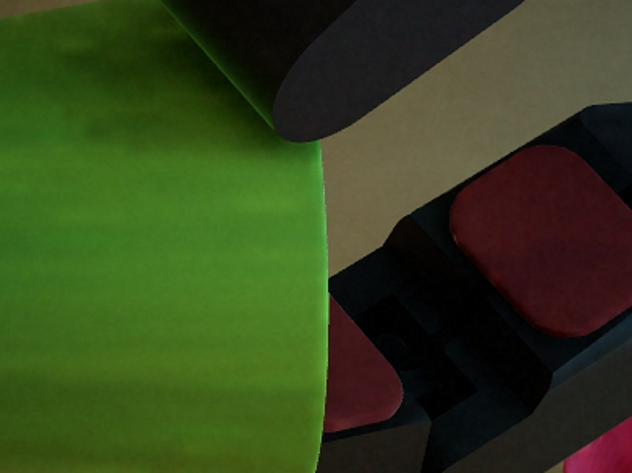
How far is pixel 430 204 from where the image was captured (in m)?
0.537

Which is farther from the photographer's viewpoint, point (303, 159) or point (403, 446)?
point (403, 446)

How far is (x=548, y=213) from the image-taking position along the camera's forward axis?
0.533 m

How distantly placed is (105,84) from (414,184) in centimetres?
44.9

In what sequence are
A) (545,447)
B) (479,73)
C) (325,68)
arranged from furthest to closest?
(479,73), (545,447), (325,68)

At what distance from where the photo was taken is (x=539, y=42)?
88.3 cm

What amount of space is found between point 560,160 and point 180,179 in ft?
0.451

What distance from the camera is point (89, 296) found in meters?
0.414

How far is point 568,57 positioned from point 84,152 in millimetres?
476

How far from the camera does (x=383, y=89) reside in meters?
0.414

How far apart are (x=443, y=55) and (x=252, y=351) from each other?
0.046m

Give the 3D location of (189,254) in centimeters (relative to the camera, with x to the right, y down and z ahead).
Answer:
(-1.6, 0.2, 41.4)

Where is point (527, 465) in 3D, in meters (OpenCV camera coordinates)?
(0.036, 0.039, 0.539)

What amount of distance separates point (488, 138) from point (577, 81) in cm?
3.0

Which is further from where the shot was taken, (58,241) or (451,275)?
(451,275)

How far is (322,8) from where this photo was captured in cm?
39.4

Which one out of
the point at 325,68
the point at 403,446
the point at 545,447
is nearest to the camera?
the point at 325,68

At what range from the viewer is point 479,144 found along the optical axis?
870 millimetres

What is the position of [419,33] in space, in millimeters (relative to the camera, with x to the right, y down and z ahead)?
(13, -26, 409)

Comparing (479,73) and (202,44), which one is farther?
(479,73)

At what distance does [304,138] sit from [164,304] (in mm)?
29

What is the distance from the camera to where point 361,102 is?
41.2 cm

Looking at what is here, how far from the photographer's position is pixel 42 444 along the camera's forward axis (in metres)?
0.427
